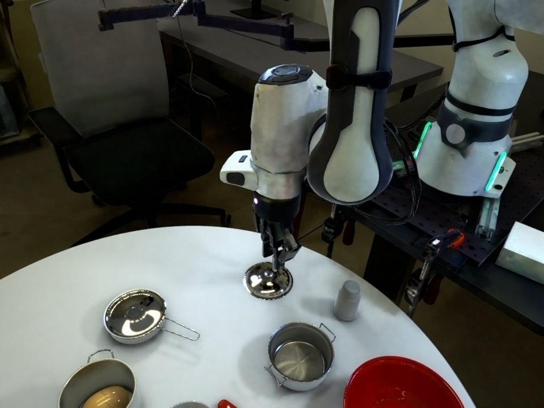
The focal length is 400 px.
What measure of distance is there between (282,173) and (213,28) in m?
1.752

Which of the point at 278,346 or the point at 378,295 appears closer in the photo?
the point at 278,346

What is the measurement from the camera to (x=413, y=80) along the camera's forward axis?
165.6cm

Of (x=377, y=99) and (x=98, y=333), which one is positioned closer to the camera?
(x=377, y=99)

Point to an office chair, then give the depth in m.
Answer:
(96, 112), 1.632 m

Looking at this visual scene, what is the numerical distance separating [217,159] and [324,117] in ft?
6.552

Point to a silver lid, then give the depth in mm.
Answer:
[273,283], 743 mm

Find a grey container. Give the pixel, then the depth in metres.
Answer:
[349, 311], 0.683 metres

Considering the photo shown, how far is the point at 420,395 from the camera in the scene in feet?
1.906

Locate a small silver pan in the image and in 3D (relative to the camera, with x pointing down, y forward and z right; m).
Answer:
(127, 341), at (0.219, 0.638, -0.230)

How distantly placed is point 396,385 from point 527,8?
55.9 centimetres

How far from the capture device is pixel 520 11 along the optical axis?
0.553m

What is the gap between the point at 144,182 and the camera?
1.469m

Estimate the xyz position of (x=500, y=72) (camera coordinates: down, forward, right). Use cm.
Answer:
(-20.2, 61.6, 35.1)

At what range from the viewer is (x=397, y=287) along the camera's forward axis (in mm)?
862

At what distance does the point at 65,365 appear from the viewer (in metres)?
0.614

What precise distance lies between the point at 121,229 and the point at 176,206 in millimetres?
302

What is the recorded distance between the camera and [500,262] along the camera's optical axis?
659mm

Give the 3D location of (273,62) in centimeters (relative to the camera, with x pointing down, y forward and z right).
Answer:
(-60.2, 170.3, 0.8)

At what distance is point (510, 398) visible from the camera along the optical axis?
136.5cm

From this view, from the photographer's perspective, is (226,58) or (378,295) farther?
(226,58)

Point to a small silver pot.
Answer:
(304, 350)
